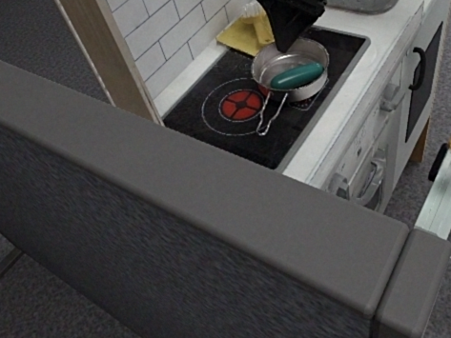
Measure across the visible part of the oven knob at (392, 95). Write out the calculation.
Real span ≈ 4.2 cm
Opposite edges: (385, 111), (398, 85)
Span in pixels = √((398 − 385)² + (111 − 85)²) = 29 px
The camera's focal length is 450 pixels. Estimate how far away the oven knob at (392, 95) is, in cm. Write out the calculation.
Depth = focal length × real span / span in pixels = 450 × 4.2 / 29 = 65.2 cm
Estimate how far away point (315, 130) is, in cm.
54.8
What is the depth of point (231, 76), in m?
0.639
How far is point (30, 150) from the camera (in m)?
0.303
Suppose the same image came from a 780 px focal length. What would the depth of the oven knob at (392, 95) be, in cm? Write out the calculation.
Depth = focal length × real span / span in pixels = 780 × 4.2 / 29 = 113.0 cm
